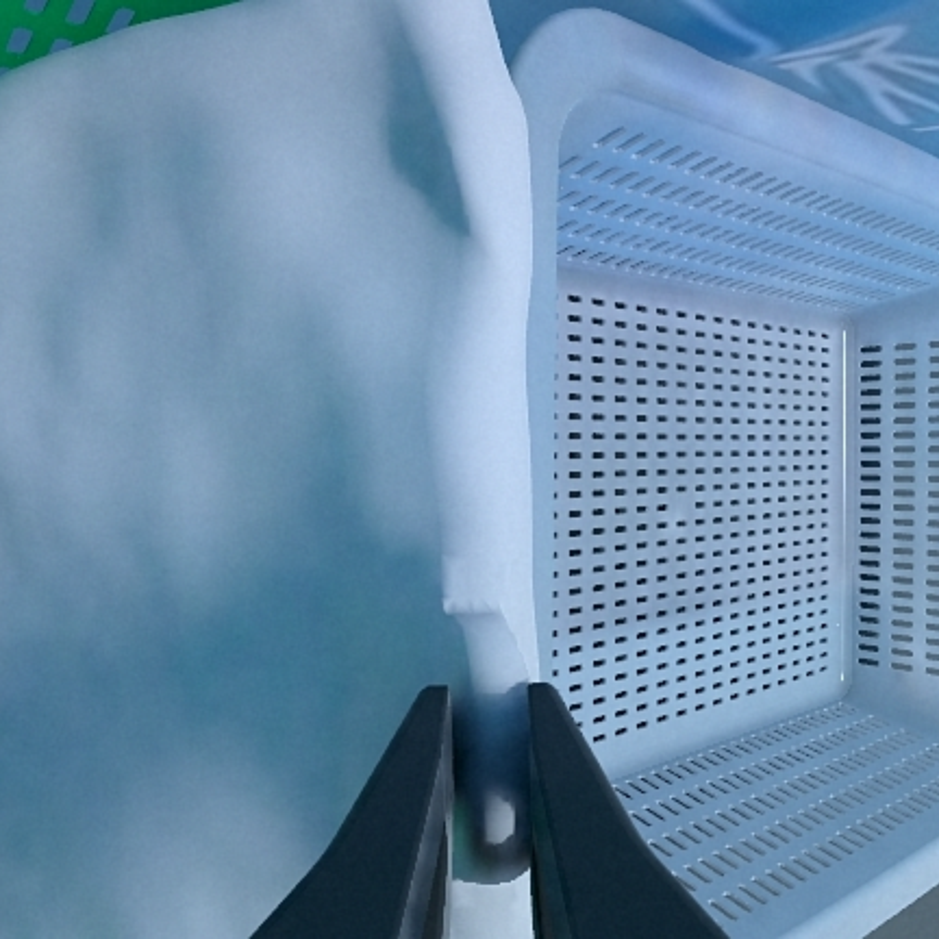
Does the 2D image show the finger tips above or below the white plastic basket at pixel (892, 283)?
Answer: The finger tips appear below the white plastic basket at pixel (892, 283) in the 2D image.
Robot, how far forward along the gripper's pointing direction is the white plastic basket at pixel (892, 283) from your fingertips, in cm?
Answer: 30.6cm or so.
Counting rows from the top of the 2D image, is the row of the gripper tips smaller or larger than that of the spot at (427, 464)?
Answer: The row number is larger for the gripper tips.
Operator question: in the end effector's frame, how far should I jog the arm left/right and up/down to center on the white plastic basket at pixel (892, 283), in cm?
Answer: It's 18.5cm to the right and 5.2cm down.
